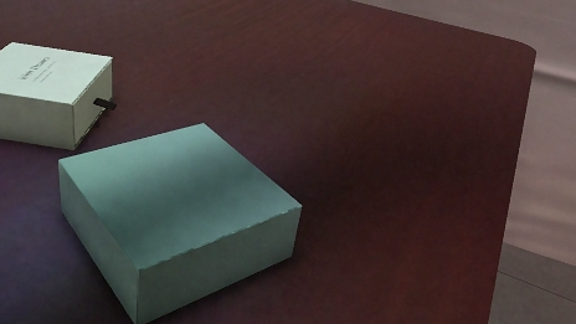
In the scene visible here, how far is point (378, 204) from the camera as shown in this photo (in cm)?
35.3

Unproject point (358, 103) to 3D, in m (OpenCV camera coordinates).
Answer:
(0.060, -0.051, 0.472)

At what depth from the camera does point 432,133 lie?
1.464 ft

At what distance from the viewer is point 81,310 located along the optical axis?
0.245m

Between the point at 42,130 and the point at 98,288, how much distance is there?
13.4 cm

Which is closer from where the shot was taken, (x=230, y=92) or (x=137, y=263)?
(x=137, y=263)

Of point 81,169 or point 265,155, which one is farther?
point 265,155

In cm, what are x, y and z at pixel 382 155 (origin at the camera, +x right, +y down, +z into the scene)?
(6.8, -0.5, 40.5)

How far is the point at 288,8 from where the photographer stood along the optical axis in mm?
679

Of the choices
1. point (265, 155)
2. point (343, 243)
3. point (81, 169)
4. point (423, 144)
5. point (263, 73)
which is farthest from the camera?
point (263, 73)

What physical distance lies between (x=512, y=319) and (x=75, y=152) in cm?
124.9

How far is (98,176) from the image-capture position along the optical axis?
0.891ft

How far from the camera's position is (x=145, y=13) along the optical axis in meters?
0.591

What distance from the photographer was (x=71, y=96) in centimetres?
33.6

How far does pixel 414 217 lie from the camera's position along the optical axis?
0.347 meters

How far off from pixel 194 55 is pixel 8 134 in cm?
21.0

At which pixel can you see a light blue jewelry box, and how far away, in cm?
[193,184], 28.0 cm

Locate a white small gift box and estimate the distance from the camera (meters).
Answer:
(30, 80), 0.346 meters

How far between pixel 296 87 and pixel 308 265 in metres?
0.221
